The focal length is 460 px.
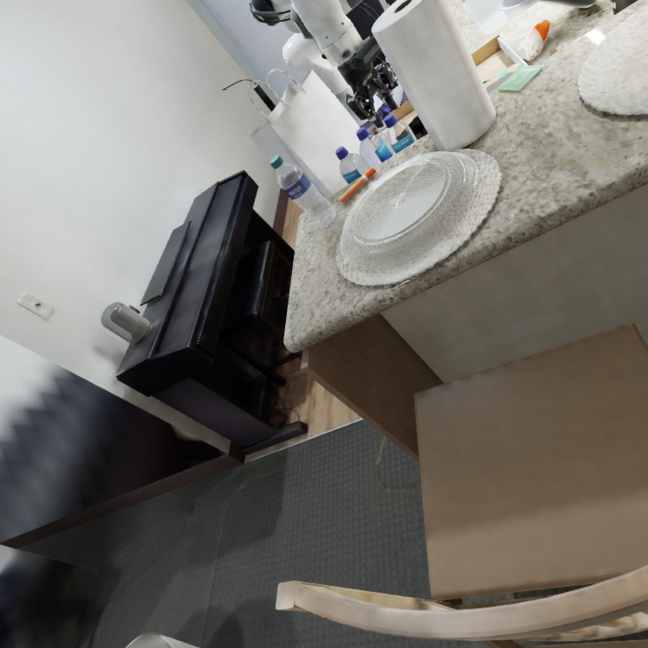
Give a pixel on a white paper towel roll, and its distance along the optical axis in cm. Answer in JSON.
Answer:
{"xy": [449, 116], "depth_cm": 91.2}

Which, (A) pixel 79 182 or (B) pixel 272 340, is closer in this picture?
(A) pixel 79 182

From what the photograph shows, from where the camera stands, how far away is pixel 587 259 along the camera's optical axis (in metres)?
1.184

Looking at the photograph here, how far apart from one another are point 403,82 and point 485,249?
0.404 m

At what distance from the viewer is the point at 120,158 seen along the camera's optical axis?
100.16 inches

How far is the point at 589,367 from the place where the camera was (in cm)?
83.0

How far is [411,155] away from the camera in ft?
3.572

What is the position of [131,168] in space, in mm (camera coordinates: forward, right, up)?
(2583, -1053, 856)

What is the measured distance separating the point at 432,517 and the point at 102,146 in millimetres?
2483

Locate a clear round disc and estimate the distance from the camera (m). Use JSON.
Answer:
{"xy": [404, 208], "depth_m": 0.908}

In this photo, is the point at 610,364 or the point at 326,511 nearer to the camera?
the point at 610,364

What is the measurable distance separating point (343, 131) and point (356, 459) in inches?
50.49

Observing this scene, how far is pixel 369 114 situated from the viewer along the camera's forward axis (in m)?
1.105

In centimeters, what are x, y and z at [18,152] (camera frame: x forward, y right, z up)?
(204.2, -130.6, 73.8)

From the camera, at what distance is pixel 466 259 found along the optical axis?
2.511 feet

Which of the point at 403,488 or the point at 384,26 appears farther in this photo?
the point at 403,488

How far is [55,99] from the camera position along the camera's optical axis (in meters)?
2.339

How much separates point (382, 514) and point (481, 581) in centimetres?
98.7

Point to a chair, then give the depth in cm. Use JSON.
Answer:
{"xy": [585, 416], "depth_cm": 78.6}

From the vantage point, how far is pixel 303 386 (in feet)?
7.938
